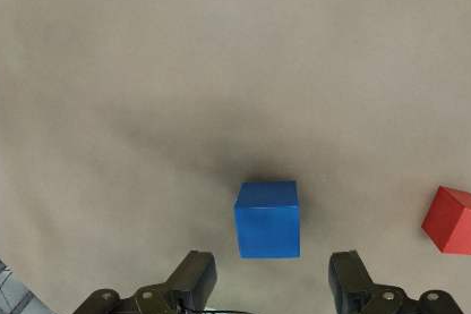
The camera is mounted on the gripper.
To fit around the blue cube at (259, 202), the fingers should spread 0.049 metres.
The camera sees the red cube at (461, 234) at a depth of 0.201 metres.
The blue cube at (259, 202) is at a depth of 0.202 metres.
